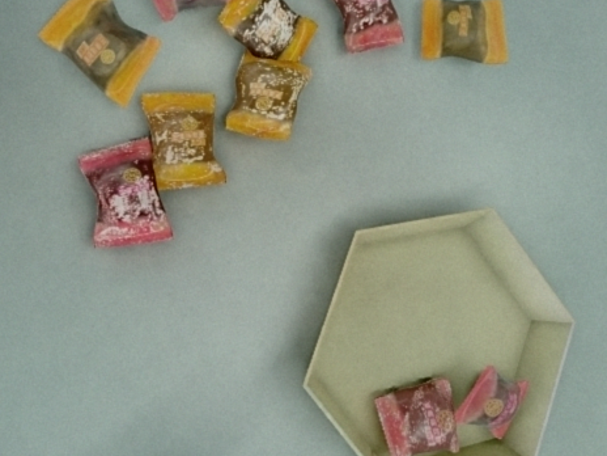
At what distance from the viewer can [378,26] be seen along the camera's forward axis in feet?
1.45

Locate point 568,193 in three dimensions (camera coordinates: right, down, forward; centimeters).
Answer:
(23.1, -3.2, 51.9)

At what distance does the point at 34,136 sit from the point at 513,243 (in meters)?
0.37

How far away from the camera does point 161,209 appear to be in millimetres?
389

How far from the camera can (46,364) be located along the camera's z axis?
0.38 meters

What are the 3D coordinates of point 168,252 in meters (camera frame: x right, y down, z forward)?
(-0.100, 0.017, 0.410)

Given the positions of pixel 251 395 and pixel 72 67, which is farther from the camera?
pixel 251 395

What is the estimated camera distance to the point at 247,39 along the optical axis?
1.340ft

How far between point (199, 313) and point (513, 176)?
0.29 meters

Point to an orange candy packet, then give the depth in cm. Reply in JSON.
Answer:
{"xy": [272, 16], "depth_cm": 40.9}

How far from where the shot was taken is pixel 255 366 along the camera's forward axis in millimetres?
430

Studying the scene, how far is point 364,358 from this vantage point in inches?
17.79

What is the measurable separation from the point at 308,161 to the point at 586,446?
1.136ft

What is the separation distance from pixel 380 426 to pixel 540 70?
1.093ft

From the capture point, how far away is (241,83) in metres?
0.41

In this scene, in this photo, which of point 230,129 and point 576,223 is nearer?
point 230,129

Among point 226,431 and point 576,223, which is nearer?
point 226,431

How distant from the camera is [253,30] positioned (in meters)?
0.41
